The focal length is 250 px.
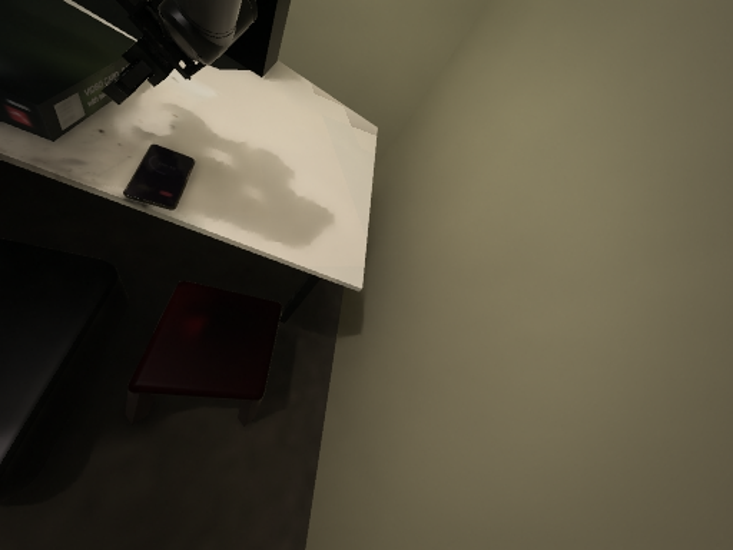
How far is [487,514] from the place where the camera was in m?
0.452

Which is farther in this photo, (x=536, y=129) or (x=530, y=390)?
(x=536, y=129)

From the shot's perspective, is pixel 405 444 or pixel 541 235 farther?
pixel 405 444

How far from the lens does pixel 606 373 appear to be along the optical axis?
38.0 cm

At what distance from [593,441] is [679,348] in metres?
0.172

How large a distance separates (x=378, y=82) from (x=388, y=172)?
52.5 centimetres

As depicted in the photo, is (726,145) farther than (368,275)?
No

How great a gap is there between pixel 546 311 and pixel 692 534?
30.3 cm

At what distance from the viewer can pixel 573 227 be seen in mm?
498

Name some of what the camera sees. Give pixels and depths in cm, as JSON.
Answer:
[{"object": "phone", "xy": [171, 176], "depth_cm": 54.4}, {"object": "red stool", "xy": [224, 324], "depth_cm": 75.6}]

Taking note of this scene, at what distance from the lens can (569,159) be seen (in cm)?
55.7

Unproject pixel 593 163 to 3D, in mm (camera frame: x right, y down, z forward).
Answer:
(463, -227, 507)

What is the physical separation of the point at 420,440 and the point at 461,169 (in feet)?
2.902

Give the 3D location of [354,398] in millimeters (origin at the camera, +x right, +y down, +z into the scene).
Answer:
(-49, 502, 1007)

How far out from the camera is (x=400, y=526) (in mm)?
606

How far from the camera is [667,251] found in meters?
0.368

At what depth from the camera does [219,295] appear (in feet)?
2.589

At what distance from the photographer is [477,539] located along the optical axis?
0.452 m
